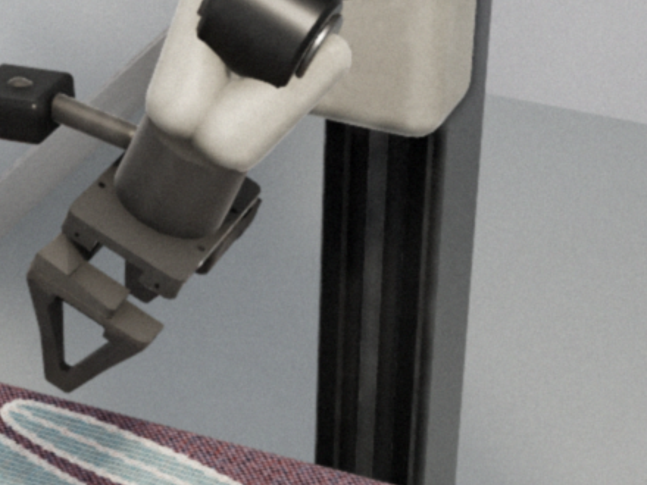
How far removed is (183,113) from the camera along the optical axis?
3.031 feet

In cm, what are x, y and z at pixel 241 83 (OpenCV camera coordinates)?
(-3.8, -7.4, 93.0)

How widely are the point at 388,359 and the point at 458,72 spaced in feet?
1.088

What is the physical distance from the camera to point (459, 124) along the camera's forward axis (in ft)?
5.085

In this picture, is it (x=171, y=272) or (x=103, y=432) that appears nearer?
(x=171, y=272)

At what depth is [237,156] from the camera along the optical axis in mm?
926

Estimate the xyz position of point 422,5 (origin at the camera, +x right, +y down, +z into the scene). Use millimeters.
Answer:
(66, -158, 1329)

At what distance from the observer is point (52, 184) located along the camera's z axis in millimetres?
2857

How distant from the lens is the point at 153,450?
1114 millimetres

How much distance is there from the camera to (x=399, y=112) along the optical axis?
1.373 m

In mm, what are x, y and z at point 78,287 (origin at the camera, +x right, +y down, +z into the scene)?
(-114, 21, 930)

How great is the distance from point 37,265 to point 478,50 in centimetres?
68.9

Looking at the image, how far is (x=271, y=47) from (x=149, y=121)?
6.9 cm

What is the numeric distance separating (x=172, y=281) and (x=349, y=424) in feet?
2.557

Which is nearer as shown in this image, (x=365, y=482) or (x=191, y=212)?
(x=191, y=212)

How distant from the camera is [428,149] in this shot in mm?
1519

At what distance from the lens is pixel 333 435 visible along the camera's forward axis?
1.686m

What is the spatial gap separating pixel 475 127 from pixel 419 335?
174 millimetres

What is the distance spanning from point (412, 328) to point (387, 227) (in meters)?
0.086

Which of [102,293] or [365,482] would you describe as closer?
[102,293]

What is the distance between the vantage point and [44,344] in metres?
0.976
